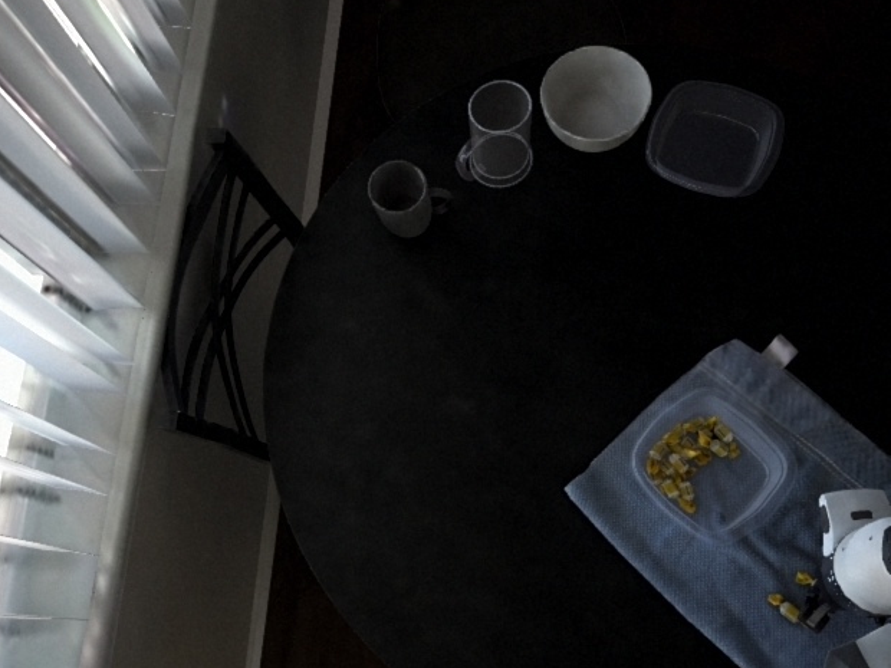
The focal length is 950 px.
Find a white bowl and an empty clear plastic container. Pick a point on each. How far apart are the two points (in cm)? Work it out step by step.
White bowl: at (581, 99), depth ≈ 148.3 cm
Empty clear plastic container: at (690, 121), depth ≈ 144.5 cm
Difference across the image ≈ 16.2 cm
Depth difference = 148.3 - 144.5 = 3.8 cm
Straight-line distance = √(difference across the image² + depth difference²) = √(16.2² + 3.8²) = 16.6 cm
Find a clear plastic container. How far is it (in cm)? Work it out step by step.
Position in the image: (756, 496)
Edge pixels: (664, 515), (761, 418)
Apparent span = √((761 - 664)² + (515 - 418)²) = 137 px
Physical span ≈ 17.7 cm
Distance = focal length · physical span / apparent span = 950 · 17.7 / 137 = 122.7 cm
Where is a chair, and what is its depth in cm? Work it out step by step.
Position in the image: (227, 150)
Edge pixels: (212, 443), (251, 159)
Apparent span = √((251 - 212)² + (443 - 159)²) = 287 px
Physical span ≈ 44.8 cm
Distance = focal length · physical span / apparent span = 950 · 44.8 / 287 = 148.3 cm
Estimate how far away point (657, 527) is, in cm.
125.4
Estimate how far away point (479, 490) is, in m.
1.320
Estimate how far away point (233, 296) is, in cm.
158.6
